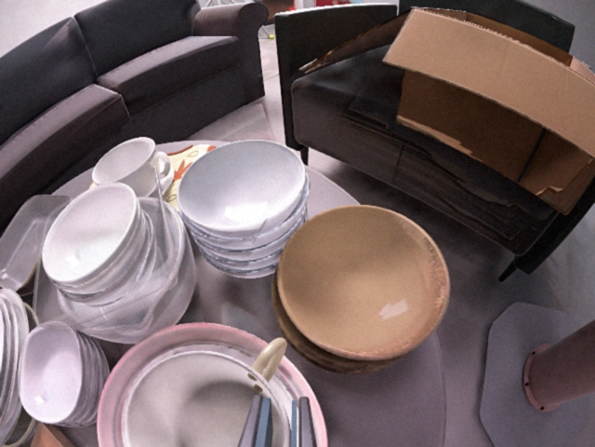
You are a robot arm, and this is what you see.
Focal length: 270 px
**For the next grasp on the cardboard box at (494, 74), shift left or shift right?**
Right, no doubt.

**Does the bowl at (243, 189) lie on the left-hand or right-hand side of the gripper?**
The answer is left.

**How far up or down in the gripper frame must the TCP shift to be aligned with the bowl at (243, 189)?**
Offset is 9.9 cm up.

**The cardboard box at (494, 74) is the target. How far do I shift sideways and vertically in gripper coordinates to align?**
Move the gripper 27.1 cm right and 26.5 cm up.

